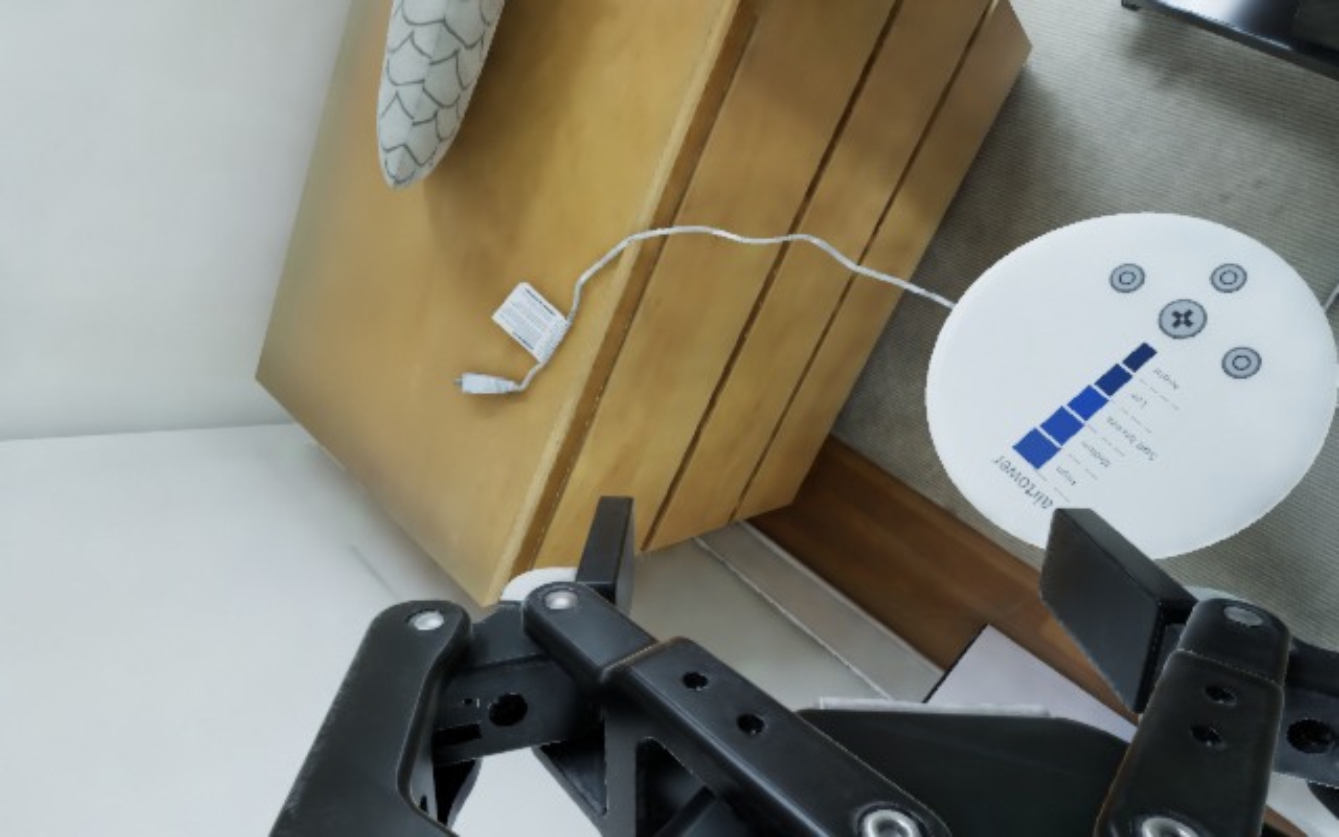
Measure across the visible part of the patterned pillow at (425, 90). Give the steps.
Real size ≈ 7.3 cm
Endpoints: (381, 84), (470, 97)
Size in the image = √((470 − 381)² + (97 − 84)²) = 90 px
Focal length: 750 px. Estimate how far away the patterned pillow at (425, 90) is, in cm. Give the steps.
Distance = focal length × real size ÷ size in the image = 750 × 7.3 ÷ 90 = 60.8 cm
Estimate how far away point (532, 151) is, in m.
0.684
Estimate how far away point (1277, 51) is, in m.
0.887
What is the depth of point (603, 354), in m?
0.701
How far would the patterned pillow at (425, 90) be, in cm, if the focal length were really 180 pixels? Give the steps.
Distance = focal length × real size ÷ size in the image = 180 × 7.3 ÷ 90 = 14.6 cm
